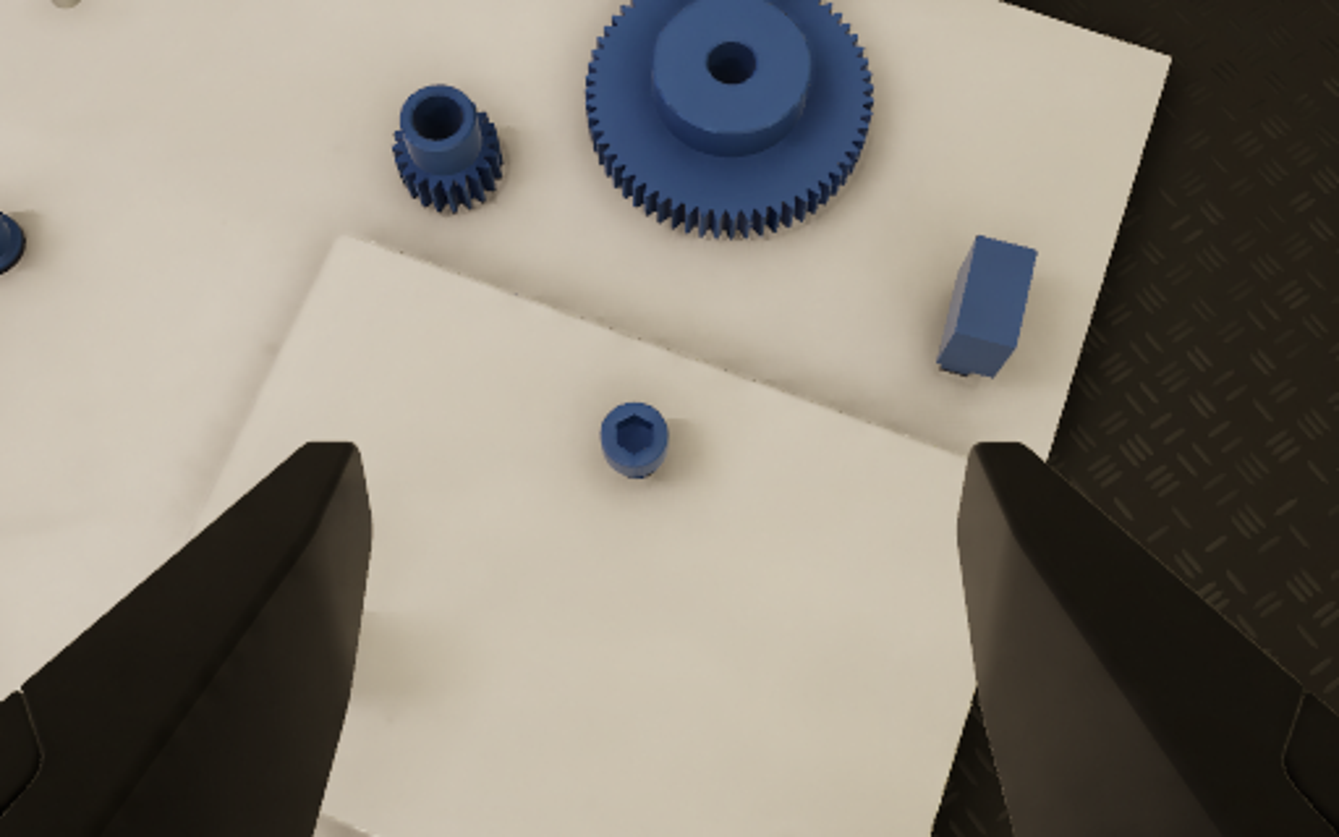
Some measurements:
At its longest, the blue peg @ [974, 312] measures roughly 0.03 m.
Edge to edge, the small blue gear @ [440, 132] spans 0.02 m.
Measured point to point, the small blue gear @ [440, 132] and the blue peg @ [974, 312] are 0.12 m apart.
